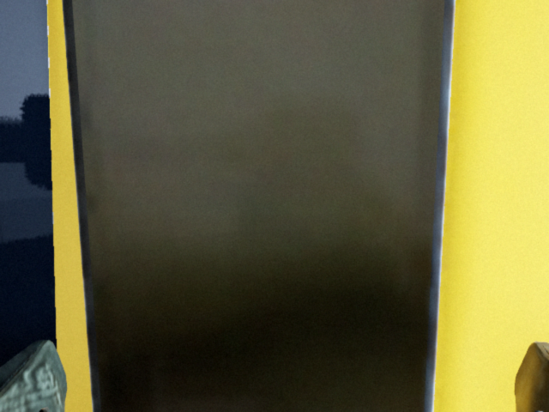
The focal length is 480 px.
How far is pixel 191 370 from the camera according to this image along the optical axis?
10.8 cm

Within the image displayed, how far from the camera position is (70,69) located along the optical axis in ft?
0.321

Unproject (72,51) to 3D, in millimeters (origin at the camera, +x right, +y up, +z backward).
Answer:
(-41, 31, -97)

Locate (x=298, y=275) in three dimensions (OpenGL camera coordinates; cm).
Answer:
(0.5, -1.5, -10.4)

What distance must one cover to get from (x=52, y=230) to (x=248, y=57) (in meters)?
0.056

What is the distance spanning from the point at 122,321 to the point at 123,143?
0.039 meters

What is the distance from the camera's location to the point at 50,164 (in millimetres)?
102

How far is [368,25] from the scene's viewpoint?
95 millimetres

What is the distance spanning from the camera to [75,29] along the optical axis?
0.096 m

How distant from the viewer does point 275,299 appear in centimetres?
10.5

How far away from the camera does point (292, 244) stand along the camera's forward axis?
0.103m

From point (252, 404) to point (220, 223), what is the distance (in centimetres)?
4.3

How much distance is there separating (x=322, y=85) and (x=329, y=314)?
0.162 feet

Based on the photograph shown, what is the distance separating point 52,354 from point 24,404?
0.013m

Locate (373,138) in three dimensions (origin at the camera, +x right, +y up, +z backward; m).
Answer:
(0.021, 0.014, -0.099)

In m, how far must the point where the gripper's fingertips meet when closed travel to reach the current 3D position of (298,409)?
0.021

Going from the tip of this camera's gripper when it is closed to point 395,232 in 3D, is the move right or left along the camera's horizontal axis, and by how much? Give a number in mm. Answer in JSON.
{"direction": "right", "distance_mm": 23}

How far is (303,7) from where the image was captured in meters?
0.095

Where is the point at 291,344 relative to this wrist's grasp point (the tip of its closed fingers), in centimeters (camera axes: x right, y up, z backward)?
(0.1, 0.1, -1.2)

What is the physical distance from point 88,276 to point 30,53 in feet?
0.158

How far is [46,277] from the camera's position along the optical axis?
0.346ft
